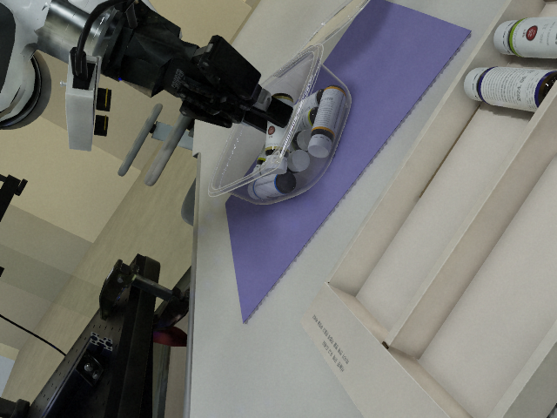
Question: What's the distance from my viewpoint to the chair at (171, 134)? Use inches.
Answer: Approx. 63.4 inches.

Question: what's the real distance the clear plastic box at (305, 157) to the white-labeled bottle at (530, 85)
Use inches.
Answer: Approx. 9.6 inches.

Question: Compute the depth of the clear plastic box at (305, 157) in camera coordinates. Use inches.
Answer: Approx. 20.9 inches.

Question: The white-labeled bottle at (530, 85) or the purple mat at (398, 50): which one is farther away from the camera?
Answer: The purple mat.

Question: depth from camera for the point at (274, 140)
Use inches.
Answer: Approx. 21.4 inches.

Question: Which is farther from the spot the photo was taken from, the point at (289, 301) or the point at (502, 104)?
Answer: The point at (289, 301).

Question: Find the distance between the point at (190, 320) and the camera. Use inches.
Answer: Approx. 27.0 inches.

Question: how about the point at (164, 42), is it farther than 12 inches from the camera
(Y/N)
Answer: Y.

